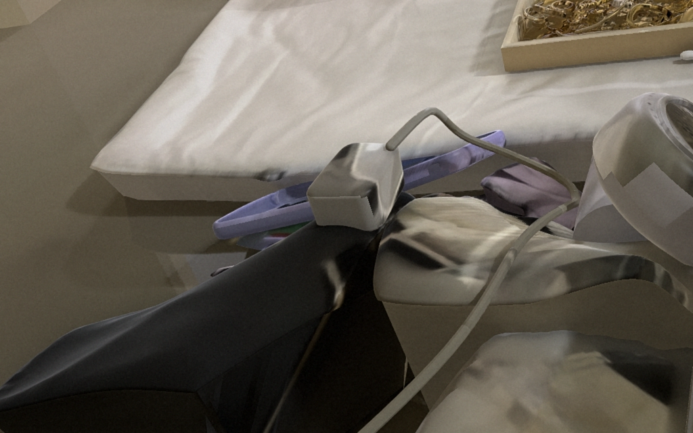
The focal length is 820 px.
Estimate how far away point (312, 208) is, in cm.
34.1
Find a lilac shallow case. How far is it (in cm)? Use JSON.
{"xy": [257, 215], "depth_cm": 42.3}
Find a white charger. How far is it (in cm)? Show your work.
Location: (333, 195)
Edge pixels: (314, 180), (401, 190)
Span in pixels = sqrt((401 - 314)^2 + (190 - 180)^2) = 88 px
Actual span: about 3.8 cm
Depth = focal length * actual span / span in pixels = 820 * 3.8 / 88 = 35.4 cm
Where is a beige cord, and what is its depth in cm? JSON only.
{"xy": [486, 297], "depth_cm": 26.0}
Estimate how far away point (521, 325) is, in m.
0.27
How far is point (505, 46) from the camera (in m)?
0.49
